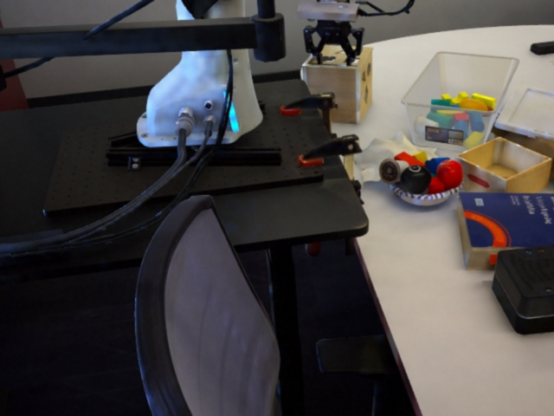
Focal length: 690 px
Depth to the black ball at x=412, y=181, please.
A: 0.31 m
B: 0.63 m
C: 1.28 m
D: 2.59 m
-> C
What margin of depth does the white flat lid at x=525, y=113 have over the black box at x=535, y=273?
A: 0.25 m
B: 0.50 m
C: 1.03 m
-> B
Check which of the surface at x=313, y=30 and the chair at x=183, y=297 is farther from the camera.
A: the surface at x=313, y=30
B: the chair at x=183, y=297
-> A
At what distance from the camera does the surface at x=29, y=367 appear?
A: 0.52 m
B: 1.05 m
C: 4.22 m
D: 2.10 m
-> D
Relative to the camera, is the surface at x=415, y=216 nearer than the surface at x=157, y=190?
A: No
B: Yes
-> A
